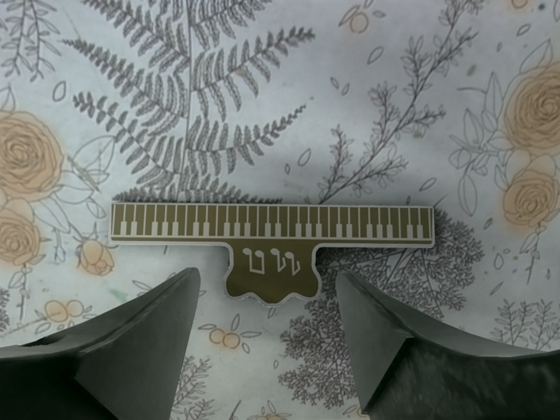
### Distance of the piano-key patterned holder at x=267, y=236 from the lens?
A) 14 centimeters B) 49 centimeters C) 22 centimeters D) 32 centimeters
A

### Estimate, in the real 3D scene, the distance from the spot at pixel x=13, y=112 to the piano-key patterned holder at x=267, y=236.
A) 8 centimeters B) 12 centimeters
B

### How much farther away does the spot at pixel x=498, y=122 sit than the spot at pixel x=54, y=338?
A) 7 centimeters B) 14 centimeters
A

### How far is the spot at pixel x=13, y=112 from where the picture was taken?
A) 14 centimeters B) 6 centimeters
A

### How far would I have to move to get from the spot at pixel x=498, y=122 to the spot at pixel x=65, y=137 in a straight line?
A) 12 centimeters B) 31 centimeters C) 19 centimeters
C

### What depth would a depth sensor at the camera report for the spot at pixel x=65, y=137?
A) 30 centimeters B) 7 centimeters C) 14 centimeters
C

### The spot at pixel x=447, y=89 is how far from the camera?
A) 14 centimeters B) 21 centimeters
A

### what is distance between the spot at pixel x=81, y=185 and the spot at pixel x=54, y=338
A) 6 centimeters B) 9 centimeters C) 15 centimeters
B

